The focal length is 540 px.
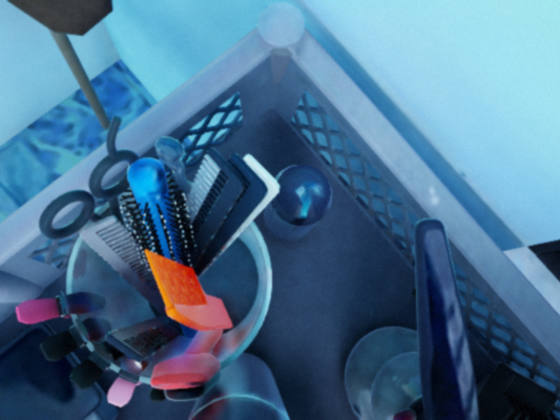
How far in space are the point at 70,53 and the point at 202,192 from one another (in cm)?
80.1

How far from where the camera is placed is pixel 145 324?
33.9cm

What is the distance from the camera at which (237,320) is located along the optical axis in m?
0.43

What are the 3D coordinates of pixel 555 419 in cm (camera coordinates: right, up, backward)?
(20.3, -15.4, -40.2)

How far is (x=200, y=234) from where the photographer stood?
0.32 meters

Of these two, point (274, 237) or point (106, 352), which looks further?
point (274, 237)

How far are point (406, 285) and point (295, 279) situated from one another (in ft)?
0.30

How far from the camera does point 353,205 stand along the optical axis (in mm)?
456

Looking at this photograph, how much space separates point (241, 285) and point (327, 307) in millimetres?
73

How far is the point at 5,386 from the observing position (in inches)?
14.08

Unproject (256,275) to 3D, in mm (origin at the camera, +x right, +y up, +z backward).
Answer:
(-19, -53, -433)

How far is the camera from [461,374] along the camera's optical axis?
10.71 inches

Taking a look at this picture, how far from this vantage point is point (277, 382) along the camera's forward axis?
427mm

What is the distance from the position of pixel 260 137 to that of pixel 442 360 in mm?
253

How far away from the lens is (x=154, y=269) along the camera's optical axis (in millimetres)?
235

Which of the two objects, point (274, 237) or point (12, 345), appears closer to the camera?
point (12, 345)

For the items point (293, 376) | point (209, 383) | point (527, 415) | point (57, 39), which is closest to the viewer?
point (209, 383)

